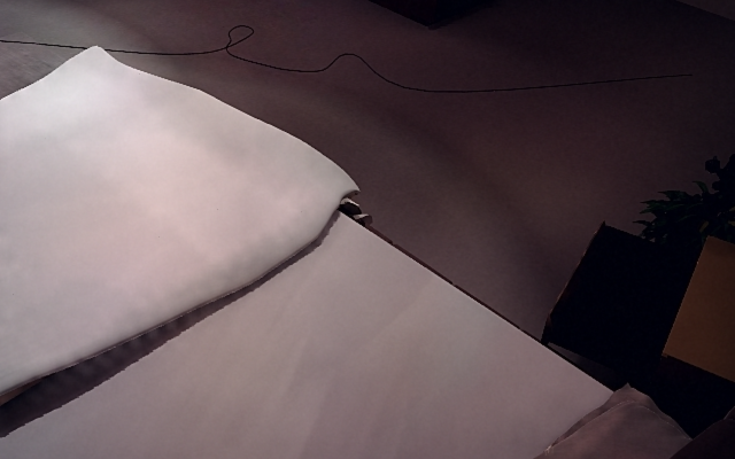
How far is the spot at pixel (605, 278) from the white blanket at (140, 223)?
Estimated: 1.25 meters.

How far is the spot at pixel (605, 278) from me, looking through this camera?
It's roughly 2.18 meters from the lens.

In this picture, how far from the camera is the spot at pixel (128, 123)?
The depth is 2.24 meters.

